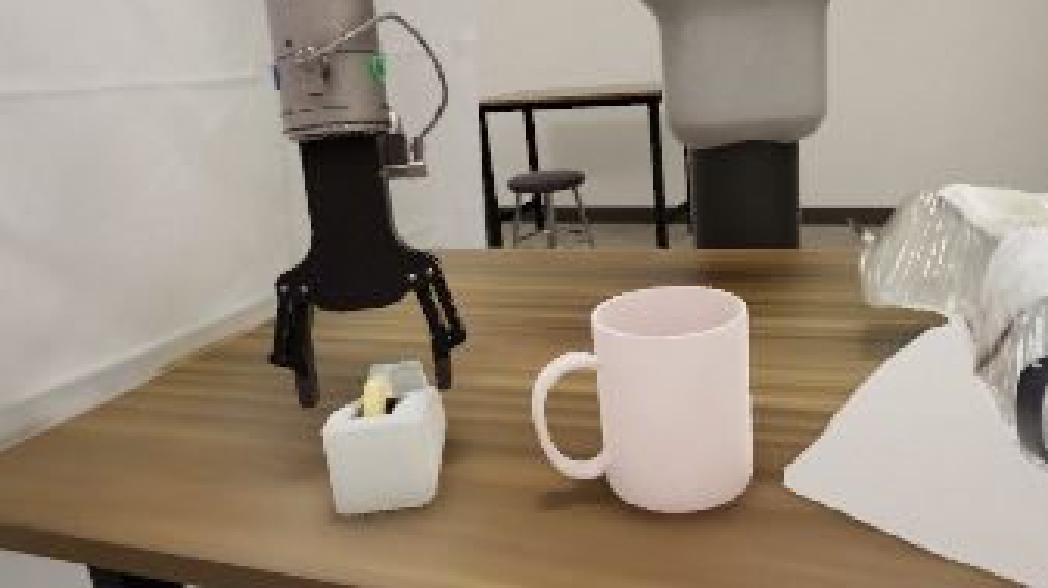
how wide would u say the pink mug seen at (667,427) is
Reply in plain English. Answer: Looks like 4.3 in.
Tell me the distance from the camera to the pink mug seen at (667,427). Reply in plain English. Answer: 15.7 in from the camera.
Can you tell how far the white tape dispenser seen at (380,477) is from the camera? Reply in plain English. Answer: It's about 17.0 in away.
